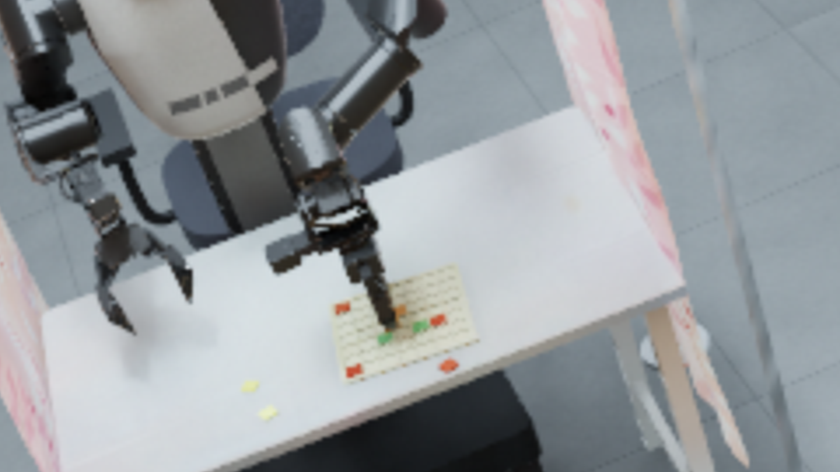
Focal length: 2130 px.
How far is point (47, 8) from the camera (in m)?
3.258
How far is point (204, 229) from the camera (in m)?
4.232
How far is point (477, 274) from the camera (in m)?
3.381
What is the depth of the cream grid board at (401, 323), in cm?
334.1
